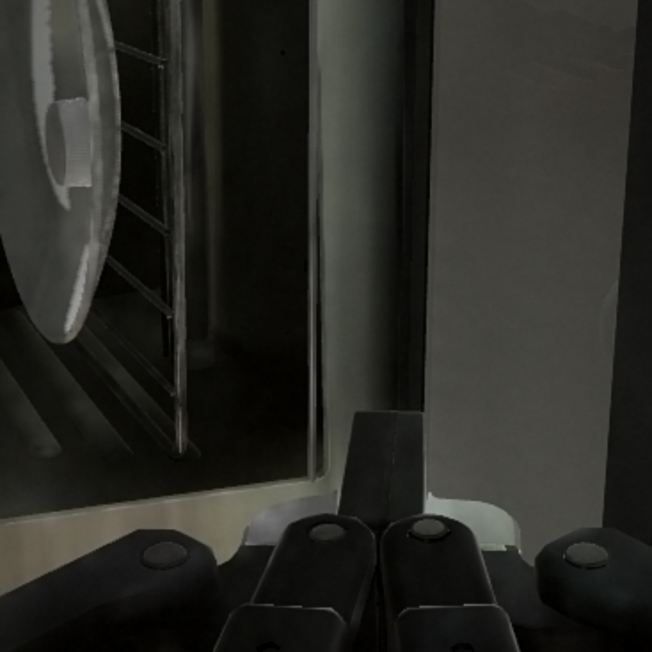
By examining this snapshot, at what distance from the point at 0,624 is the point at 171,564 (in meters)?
0.02

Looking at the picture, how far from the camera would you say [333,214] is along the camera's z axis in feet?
1.22

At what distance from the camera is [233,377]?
0.48m

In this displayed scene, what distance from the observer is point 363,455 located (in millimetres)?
183

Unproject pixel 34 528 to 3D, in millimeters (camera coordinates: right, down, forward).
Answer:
(-81, 56, 377)

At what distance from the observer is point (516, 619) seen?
151 millimetres

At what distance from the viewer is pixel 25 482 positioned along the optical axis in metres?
0.40

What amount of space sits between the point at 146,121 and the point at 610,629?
445 millimetres

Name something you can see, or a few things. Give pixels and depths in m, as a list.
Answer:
- plate (29, 32): 0.478 m
- oven rack (180, 375): 0.387 m

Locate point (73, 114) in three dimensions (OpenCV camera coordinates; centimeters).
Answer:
(-7.9, -6.6, 41.2)

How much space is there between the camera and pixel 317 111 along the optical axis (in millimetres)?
363

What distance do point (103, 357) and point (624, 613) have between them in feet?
1.21

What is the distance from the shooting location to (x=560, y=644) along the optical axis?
0.486 feet

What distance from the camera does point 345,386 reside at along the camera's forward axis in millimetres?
391

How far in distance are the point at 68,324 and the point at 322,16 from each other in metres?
0.14

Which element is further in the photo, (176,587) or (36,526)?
(36,526)
